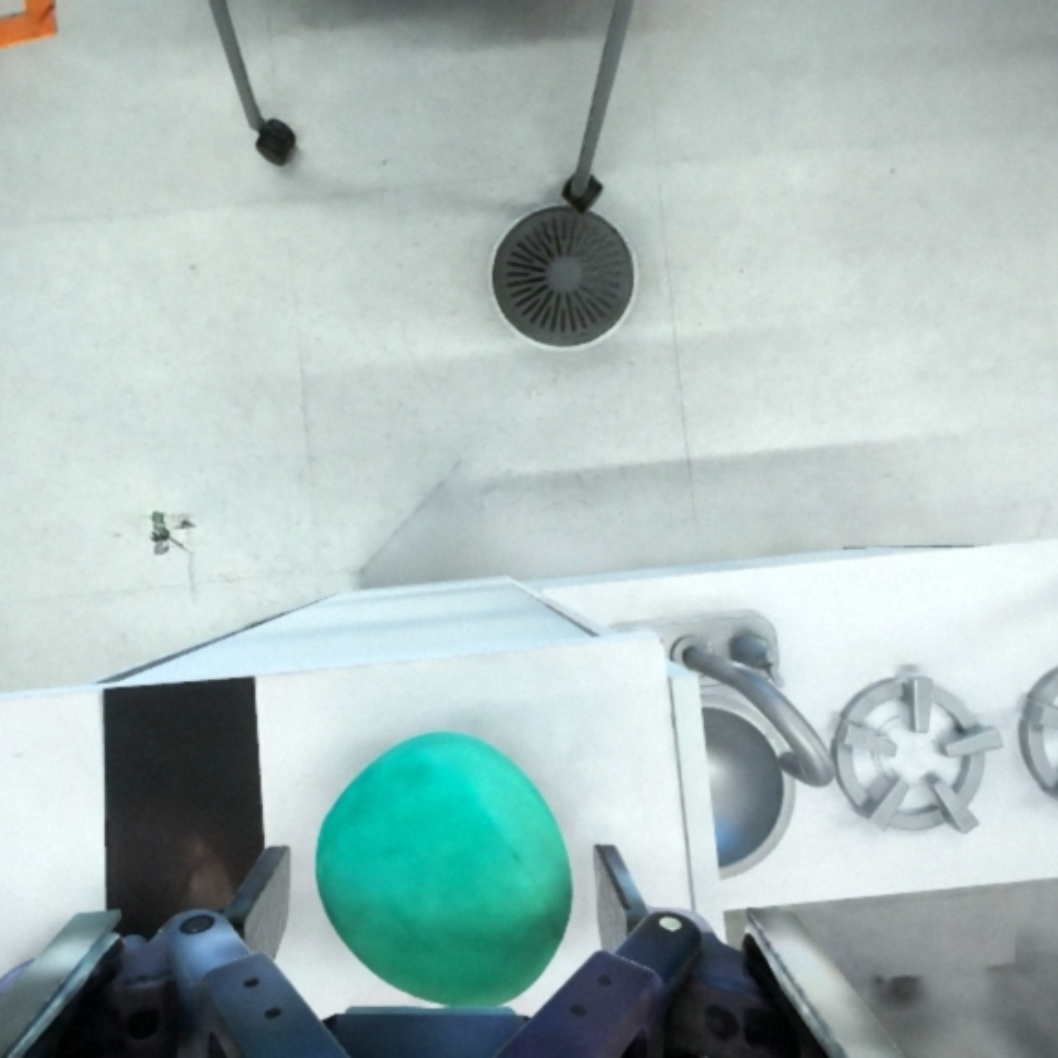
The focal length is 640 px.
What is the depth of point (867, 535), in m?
1.025
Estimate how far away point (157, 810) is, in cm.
20.0
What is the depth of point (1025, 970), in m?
1.009
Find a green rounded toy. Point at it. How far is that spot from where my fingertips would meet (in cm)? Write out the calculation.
Where the fingertips would meet: at (442, 859), depth ≈ 18.6 cm
Green rounded toy: at (483, 886), depth ≈ 14.3 cm
Forward = object depth - fingertip depth = 14.3 - 18.6 = -4.3 cm
Right of the fingertips ≈ 1.0 cm
Down from the fingertips ≈ -1.6 cm
Total distance = sqrt(forward^2 + right^2 + down^2) = sqrt((-4.3)^2 + 1.0^2 + (-1.6)^2) = 4.7 cm
